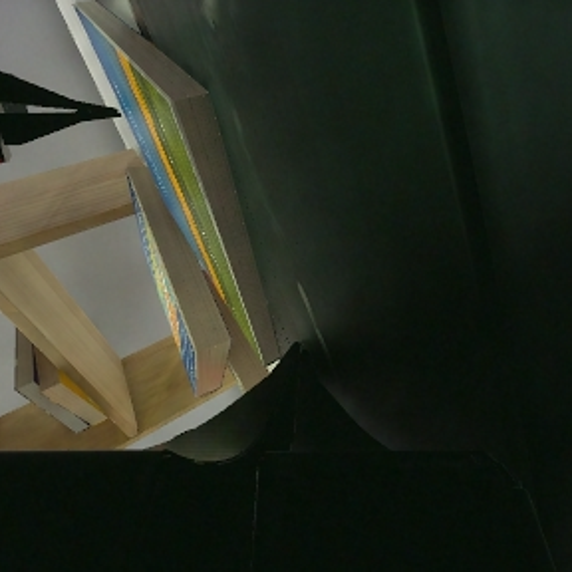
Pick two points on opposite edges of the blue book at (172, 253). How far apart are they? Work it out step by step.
Physical size ≈ 22.5 cm
Opposite edges: (141, 167), (220, 386)
Apparent size = √((220 − 141)² + (386 − 167)²) = 233 px
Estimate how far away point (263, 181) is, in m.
0.091
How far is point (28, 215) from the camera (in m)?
0.394
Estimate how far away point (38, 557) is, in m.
0.023
